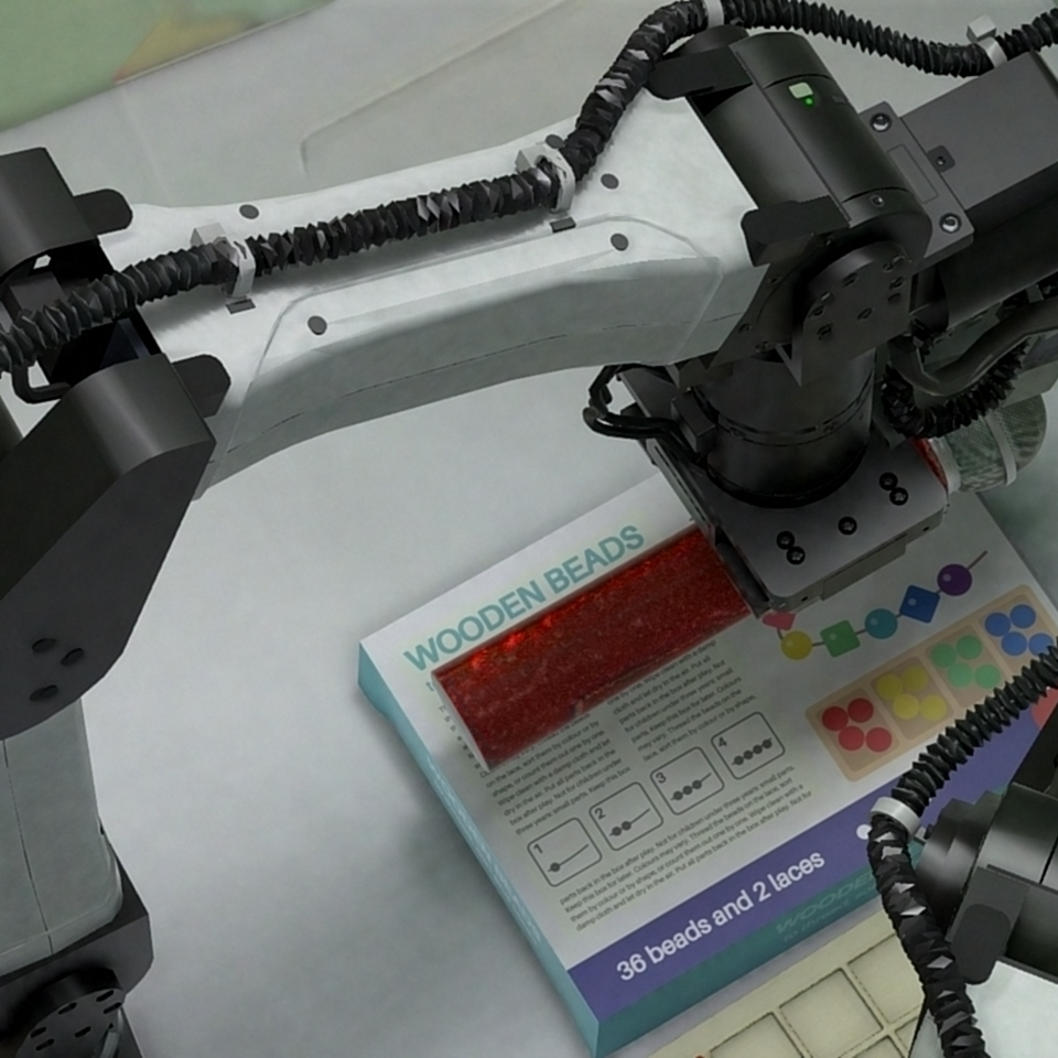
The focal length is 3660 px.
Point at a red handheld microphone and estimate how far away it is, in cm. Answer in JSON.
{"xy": [505, 698], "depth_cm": 119.5}
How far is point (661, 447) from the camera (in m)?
1.155
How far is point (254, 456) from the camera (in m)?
0.906
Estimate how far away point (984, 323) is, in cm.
116.2
